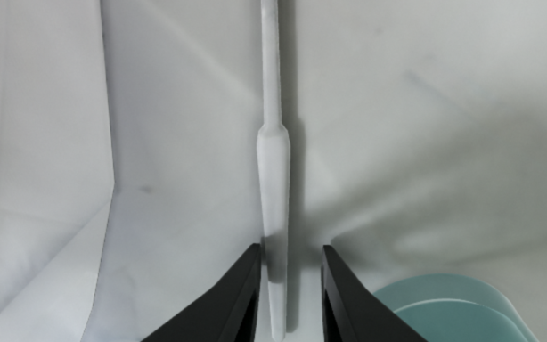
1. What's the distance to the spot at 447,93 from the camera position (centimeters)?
8.7cm
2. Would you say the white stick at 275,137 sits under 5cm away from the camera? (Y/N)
N
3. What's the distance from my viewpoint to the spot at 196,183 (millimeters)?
107mm
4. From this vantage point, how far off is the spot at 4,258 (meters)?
0.126m
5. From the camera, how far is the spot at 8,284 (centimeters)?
13.3cm
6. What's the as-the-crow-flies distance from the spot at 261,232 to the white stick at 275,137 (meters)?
0.040m
